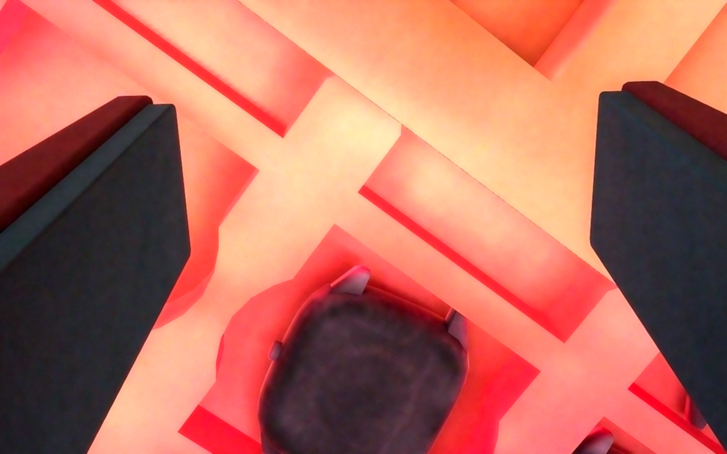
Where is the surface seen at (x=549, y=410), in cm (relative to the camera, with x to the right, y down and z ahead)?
(4.3, 4.2, 19.7)

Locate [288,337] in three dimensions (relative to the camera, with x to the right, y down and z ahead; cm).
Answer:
(-1.7, 2.5, 19.8)

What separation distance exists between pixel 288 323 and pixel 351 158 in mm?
49

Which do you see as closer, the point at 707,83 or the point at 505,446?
the point at 707,83

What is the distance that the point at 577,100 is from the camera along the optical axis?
0.138 meters

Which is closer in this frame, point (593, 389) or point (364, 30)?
point (364, 30)

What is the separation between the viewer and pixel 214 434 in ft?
0.667

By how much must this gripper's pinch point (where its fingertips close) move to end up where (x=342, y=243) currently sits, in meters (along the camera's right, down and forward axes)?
(-0.008, 0.011, 0.095)

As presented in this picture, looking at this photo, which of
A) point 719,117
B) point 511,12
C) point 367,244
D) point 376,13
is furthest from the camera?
point 367,244

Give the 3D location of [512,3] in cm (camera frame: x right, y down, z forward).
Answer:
(2.6, -3.9, 15.2)

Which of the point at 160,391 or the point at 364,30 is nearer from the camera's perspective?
the point at 364,30

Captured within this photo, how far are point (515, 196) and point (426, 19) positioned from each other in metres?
0.032

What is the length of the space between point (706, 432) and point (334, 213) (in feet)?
0.380

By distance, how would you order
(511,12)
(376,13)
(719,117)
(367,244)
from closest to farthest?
(719,117), (376,13), (511,12), (367,244)

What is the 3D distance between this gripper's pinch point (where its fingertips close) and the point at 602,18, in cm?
5.3

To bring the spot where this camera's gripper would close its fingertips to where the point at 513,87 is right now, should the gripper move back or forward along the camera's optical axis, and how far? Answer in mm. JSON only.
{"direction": "forward", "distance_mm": 29}

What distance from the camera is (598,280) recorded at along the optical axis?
0.651 ft

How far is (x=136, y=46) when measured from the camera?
171 mm

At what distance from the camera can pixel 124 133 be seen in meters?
0.088

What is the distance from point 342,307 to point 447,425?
0.154 ft

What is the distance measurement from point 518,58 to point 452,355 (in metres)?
0.084

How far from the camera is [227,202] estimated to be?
198 mm

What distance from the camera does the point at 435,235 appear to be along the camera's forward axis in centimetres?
20.3

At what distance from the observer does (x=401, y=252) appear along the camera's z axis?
0.609 feet

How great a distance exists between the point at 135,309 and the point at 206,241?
118 millimetres

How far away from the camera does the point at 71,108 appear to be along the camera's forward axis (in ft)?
0.623

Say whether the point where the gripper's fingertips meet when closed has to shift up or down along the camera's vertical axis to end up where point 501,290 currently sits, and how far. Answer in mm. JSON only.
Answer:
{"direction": "down", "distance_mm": 22}
